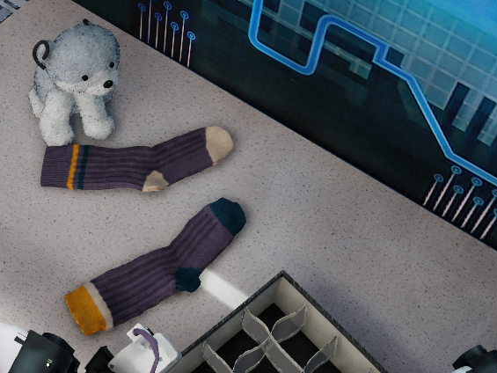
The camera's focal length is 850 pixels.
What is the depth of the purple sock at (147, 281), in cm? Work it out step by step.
Actual size ≈ 32.0 cm
Endpoints: (79, 325), (245, 219)
Size in pixels = √((245 − 79)² + (325 − 219)²) = 197 px
Distance from the camera = focal length × actual size / size in pixels = 850 × 32.0 / 197 = 138.1 cm
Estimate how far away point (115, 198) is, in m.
1.409
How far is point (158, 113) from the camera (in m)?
1.516
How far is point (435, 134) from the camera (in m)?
1.330
